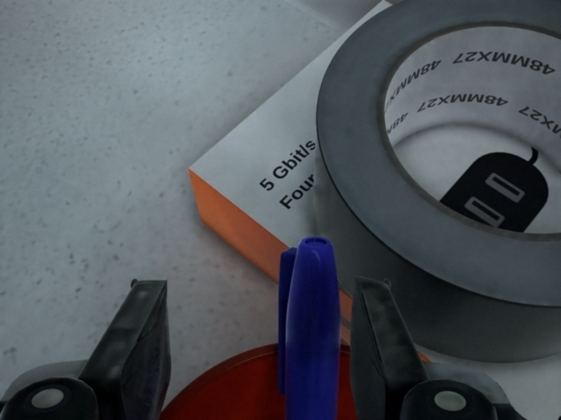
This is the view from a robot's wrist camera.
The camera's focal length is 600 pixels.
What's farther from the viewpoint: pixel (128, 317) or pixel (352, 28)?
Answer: Pixel (352, 28).
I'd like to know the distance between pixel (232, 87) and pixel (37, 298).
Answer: 138 millimeters.
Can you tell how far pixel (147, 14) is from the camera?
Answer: 337 millimeters.
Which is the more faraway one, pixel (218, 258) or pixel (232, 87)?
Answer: Pixel (232, 87).
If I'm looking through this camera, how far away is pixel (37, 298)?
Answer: 252 millimeters.
